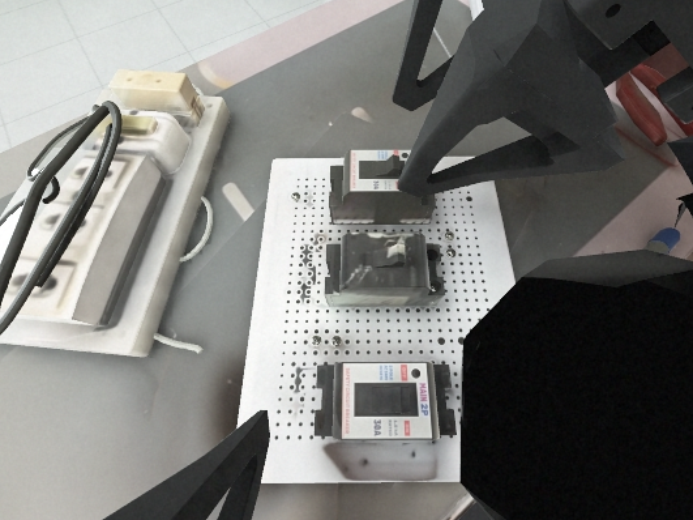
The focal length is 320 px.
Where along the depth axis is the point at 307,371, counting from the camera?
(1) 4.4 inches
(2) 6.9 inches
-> 2
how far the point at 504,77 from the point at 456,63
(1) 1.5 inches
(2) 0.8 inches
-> 2
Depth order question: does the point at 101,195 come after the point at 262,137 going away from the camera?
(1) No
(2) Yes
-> 1
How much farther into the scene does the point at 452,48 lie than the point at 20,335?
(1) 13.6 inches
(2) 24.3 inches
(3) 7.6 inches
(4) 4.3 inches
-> 4
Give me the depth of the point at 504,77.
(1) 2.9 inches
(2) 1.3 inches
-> 1
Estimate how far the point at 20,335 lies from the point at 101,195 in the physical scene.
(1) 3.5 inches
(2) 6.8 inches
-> 1
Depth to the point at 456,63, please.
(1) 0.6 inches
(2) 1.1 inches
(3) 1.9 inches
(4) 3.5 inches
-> 4
